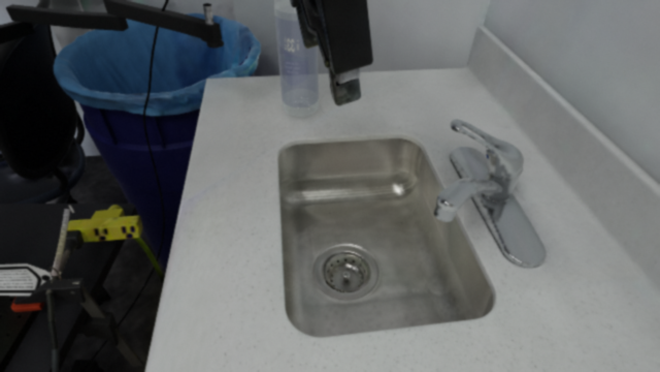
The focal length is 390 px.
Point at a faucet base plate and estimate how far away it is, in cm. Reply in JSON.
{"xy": [503, 216], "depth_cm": 55.7}
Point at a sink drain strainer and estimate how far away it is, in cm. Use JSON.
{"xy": [347, 279], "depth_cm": 69.6}
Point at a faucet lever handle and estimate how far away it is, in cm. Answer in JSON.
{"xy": [508, 169], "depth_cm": 53.2}
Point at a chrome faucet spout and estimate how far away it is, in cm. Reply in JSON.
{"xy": [460, 196], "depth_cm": 40.2}
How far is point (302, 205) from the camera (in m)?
0.802
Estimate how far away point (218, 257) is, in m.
0.517
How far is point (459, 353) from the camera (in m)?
0.428
